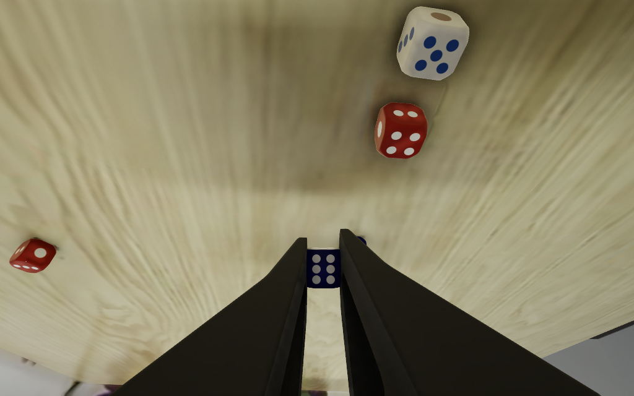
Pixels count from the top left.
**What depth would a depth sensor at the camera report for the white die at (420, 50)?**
8.0 cm

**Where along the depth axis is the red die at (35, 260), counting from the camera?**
16.9 cm

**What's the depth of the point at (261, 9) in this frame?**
8.6 cm

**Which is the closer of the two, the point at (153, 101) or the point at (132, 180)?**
the point at (153, 101)

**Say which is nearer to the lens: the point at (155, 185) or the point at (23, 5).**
the point at (23, 5)

